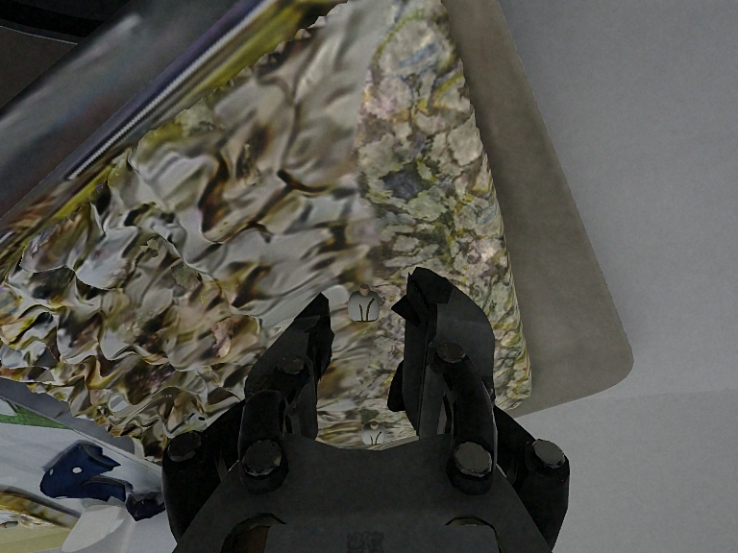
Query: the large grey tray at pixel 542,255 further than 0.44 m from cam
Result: no
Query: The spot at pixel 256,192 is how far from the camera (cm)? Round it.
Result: Somewhere near 14 cm.
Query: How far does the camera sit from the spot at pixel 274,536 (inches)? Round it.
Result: Somewhere near 3 in.
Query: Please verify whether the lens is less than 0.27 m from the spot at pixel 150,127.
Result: yes
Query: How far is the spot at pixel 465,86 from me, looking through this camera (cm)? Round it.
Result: Looks like 13 cm.
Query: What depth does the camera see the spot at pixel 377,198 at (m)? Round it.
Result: The camera is 0.14 m from the spot at pixel 377,198.
